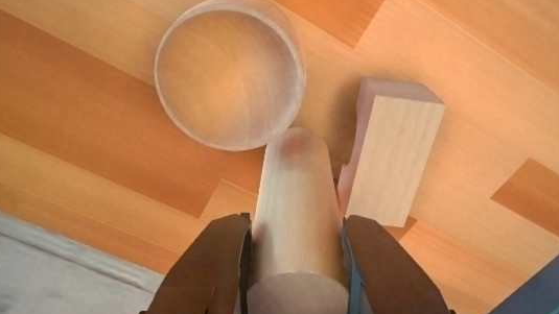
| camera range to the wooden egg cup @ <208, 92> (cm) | 13.5 |
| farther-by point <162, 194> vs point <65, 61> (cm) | 3.1 |
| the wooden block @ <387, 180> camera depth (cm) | 16.2 |
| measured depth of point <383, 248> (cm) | 9.2 |
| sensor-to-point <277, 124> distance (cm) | 12.7 |
